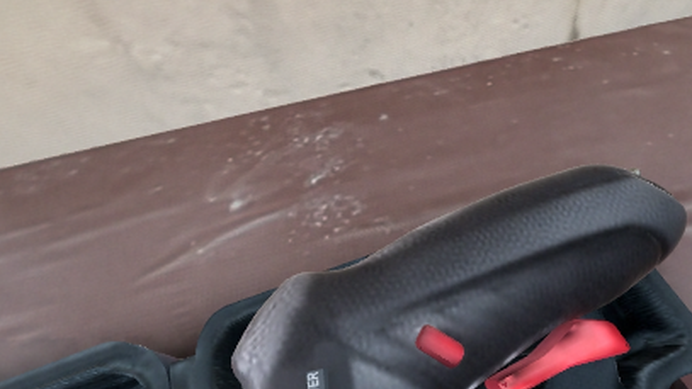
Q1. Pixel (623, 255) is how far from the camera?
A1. 0.081 m.

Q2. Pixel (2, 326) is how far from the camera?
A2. 0.178 m.

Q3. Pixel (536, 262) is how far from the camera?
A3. 0.082 m.

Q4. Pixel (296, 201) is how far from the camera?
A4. 0.192 m.

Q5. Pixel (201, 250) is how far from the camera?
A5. 0.184 m.

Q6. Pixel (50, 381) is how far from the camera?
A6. 0.133 m.

